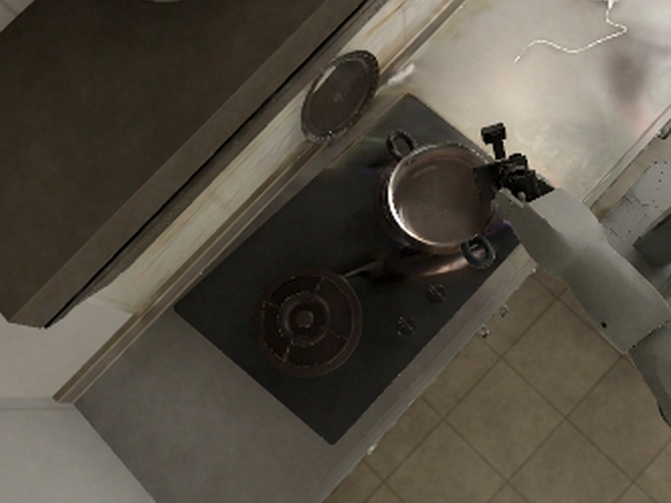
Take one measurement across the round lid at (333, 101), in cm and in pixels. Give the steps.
Actual size: about 23.6 cm
Opposite edges: (303, 133), (375, 60)
Size in the image = sqrt((375 - 303)^2 + (133 - 60)^2) = 103 px
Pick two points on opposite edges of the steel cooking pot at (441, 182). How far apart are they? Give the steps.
Actual size: about 24.0 cm
Opposite edges: (441, 141), (441, 254)
Size in the image = 254 - 141 = 113 px
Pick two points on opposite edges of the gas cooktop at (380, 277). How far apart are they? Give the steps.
Actual size: about 47.5 cm
Opposite edges: (293, 197), (438, 331)
Size in the image = sqrt((438 - 293)^2 + (331 - 197)^2) = 197 px
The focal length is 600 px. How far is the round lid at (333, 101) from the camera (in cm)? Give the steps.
Distance = focal length * actual size / size in the image = 600 * 23.6 / 103 = 137.5 cm
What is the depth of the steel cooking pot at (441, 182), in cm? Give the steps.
Distance = focal length * actual size / size in the image = 600 * 24.0 / 113 = 127.4 cm
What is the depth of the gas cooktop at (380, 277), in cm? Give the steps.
Distance = focal length * actual size / size in the image = 600 * 47.5 / 197 = 144.7 cm
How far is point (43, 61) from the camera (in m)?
0.649
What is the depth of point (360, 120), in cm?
148.0
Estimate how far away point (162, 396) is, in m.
1.366
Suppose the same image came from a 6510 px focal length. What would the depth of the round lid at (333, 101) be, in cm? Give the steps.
Distance = focal length * actual size / size in the image = 6510 * 23.6 / 103 = 1491.6 cm
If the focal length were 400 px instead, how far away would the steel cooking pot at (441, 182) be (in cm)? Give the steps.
Distance = focal length * actual size / size in the image = 400 * 24.0 / 113 = 85.0 cm
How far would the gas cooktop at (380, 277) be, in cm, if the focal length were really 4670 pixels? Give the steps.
Distance = focal length * actual size / size in the image = 4670 * 47.5 / 197 = 1126.0 cm
